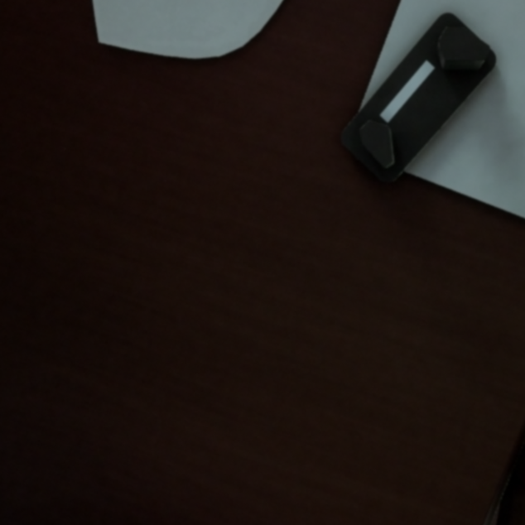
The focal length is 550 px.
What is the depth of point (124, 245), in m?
0.534
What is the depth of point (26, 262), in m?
0.550
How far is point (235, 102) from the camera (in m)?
0.498
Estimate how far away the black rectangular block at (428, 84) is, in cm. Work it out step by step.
True size ≈ 13.0 cm
Edge pixels: (361, 161), (474, 33)
Apparent size = sqrt((474 - 361)^2 + (161 - 33)^2) = 171 px
Depth = focal length * true size / apparent size = 550 * 13.0 / 171 = 41.8 cm
